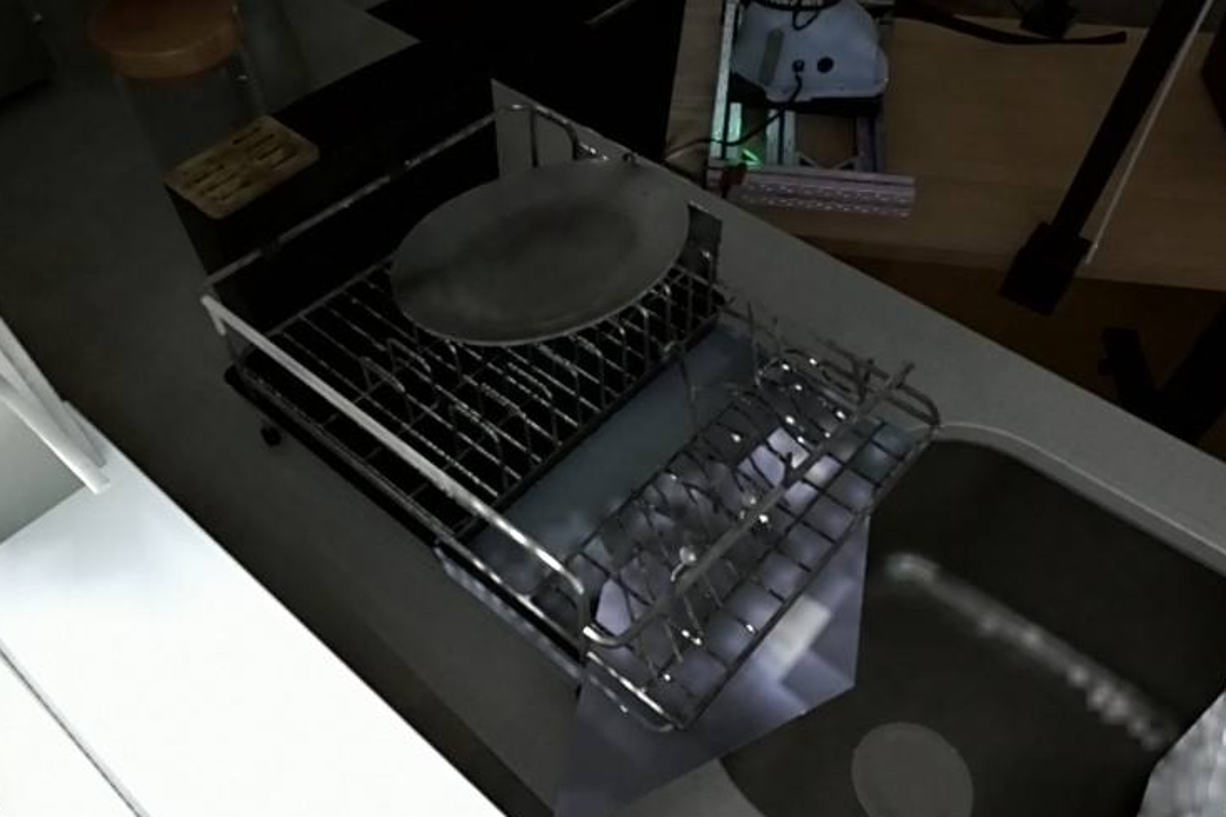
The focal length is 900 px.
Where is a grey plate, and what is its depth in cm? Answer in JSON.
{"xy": [534, 247], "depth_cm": 69.7}
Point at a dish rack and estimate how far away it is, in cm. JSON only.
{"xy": [686, 582], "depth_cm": 55.1}
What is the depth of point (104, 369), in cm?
80.1
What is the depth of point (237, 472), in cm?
73.7
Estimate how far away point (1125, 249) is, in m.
1.15
